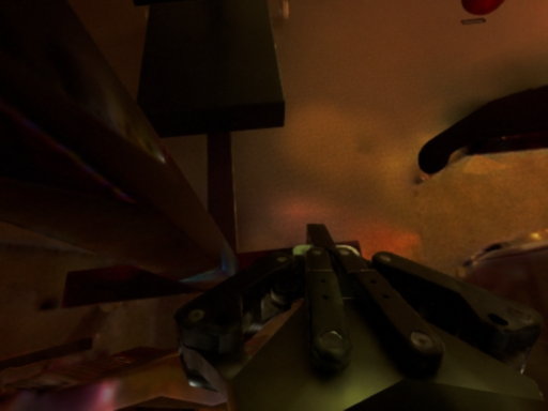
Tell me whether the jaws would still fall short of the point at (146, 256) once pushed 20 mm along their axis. yes
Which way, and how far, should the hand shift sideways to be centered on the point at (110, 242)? left 145 mm
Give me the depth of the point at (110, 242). 180 mm
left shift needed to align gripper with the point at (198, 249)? yes
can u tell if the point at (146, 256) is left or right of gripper left
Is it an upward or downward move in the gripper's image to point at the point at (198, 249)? down
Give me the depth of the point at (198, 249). 233 mm
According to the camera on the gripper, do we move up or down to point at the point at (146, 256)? down
